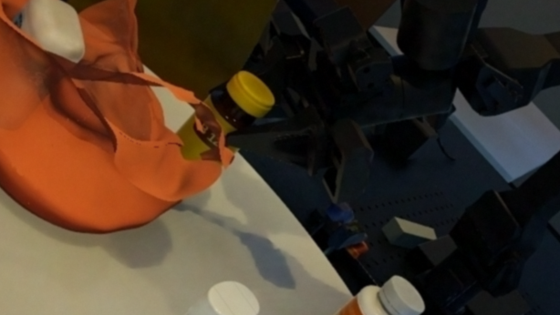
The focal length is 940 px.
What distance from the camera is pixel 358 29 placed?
74.4cm

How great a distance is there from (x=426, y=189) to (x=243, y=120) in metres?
0.743

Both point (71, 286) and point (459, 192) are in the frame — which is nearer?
point (71, 286)

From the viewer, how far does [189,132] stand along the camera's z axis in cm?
77.8

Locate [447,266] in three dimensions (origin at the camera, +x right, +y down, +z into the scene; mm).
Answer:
(193, 126, 1091)

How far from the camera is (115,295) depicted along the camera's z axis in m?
0.677

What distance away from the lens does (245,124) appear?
77.3 cm

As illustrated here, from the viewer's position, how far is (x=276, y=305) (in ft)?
2.702

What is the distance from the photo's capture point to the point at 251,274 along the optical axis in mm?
830

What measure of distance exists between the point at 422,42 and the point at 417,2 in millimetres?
36

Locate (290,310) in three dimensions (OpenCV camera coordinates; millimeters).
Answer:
(9, 136, 833)

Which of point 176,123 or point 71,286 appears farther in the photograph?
point 176,123

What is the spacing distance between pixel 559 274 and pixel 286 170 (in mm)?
759

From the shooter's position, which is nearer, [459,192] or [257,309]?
[257,309]

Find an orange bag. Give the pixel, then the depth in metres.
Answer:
(22, 96), 0.663 metres

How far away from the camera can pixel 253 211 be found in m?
0.916

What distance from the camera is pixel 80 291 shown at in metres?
0.654

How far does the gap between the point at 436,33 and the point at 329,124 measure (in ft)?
0.373
